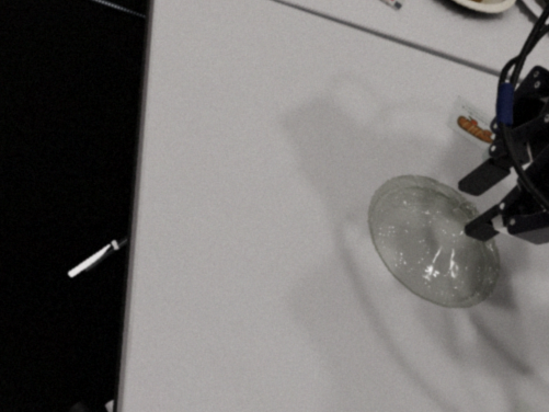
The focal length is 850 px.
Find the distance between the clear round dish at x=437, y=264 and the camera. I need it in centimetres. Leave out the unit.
64.6
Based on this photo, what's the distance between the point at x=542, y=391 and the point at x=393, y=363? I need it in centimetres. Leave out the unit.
13.4
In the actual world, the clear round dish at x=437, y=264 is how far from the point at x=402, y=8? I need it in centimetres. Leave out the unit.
31.8
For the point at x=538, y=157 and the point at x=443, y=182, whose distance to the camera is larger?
point at x=443, y=182
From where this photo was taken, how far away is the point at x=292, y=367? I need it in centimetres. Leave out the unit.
56.8
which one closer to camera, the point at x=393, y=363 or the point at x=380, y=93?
point at x=393, y=363
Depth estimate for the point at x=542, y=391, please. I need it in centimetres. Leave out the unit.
65.3
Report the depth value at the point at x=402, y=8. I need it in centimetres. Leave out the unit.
85.4
